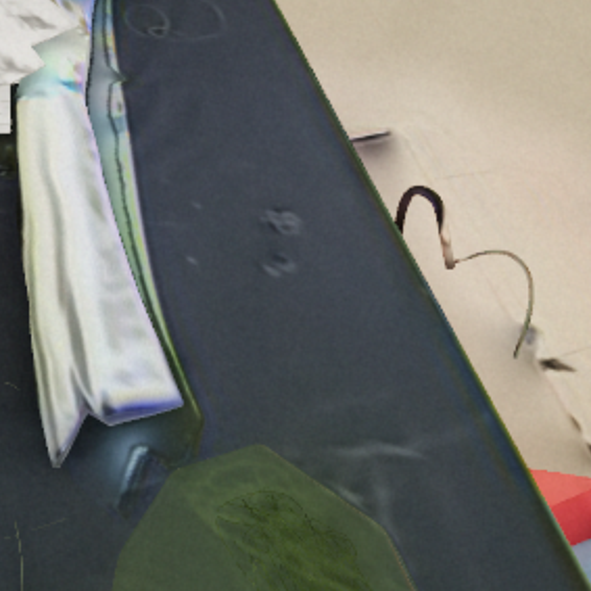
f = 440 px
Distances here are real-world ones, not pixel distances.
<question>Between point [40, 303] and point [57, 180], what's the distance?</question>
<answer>0.081 meters</answer>
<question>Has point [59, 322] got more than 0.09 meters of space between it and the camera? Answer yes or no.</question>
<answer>yes</answer>
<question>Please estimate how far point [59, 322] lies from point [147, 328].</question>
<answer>0.053 meters</answer>
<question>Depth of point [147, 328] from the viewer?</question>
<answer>0.243 meters</answer>
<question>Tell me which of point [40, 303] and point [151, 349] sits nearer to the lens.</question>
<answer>point [40, 303]</answer>
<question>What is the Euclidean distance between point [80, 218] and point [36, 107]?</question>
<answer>0.080 meters</answer>
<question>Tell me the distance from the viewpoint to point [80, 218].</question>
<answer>0.236 meters</answer>
